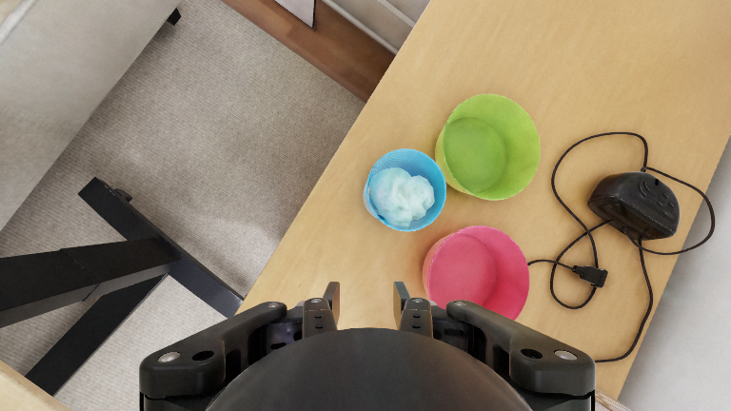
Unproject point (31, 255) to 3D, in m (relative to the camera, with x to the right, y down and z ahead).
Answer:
(-0.584, 0.087, 0.507)

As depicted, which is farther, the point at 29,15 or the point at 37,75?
the point at 37,75

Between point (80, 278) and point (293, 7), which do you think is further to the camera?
point (293, 7)

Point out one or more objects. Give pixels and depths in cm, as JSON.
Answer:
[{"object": "black cable", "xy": [599, 276], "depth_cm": 36.6}, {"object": "green bowl", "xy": [480, 147], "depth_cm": 36.6}]

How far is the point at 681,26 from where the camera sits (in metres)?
0.430

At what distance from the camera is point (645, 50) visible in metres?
0.417

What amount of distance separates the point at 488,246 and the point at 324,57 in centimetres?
100.5

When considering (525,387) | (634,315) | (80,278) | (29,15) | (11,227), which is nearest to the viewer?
(525,387)

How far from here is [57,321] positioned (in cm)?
90.3

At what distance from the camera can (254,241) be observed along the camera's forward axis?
101.6 centimetres

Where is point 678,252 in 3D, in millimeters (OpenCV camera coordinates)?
(418, 63, 388)

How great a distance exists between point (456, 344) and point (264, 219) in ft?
3.224

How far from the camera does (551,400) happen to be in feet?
0.268

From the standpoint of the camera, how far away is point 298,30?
108.3 cm

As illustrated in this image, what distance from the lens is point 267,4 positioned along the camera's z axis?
3.500 ft

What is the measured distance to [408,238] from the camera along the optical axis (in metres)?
0.346

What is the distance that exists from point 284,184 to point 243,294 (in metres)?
0.408

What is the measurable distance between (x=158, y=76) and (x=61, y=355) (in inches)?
35.37
